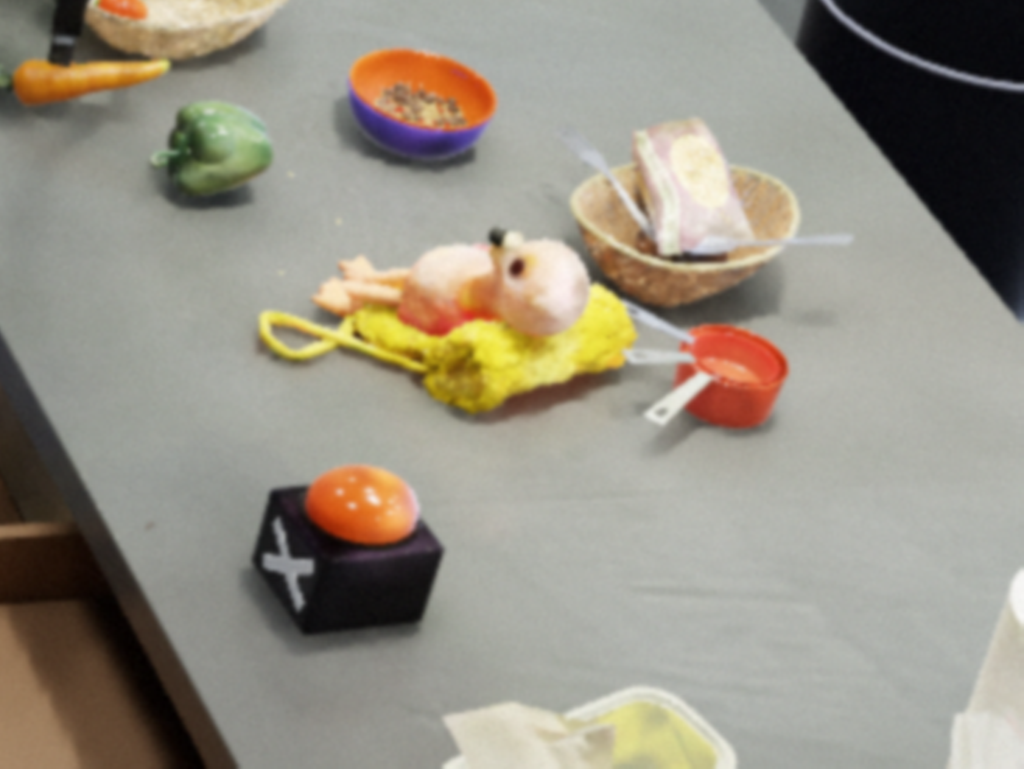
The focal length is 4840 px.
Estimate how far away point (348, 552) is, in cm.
371.5
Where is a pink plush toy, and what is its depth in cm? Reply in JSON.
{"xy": [535, 272], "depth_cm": 400.6}
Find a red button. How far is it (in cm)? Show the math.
Pixel: (356, 524)
Endpoints: (251, 558), (436, 538)
Size in the image = √((436 - 251)² + (558 - 538)²) = 186 px
Actual size ≈ 15.0 cm
Depth = focal length · actual size / size in the image = 4840 · 15.0 / 186 = 390.3 cm
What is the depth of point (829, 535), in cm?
399.4
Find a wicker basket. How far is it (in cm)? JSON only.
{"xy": [628, 269], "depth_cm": 420.8}
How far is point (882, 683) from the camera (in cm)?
383.1
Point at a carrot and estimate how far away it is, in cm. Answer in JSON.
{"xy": [76, 85], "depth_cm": 430.6}
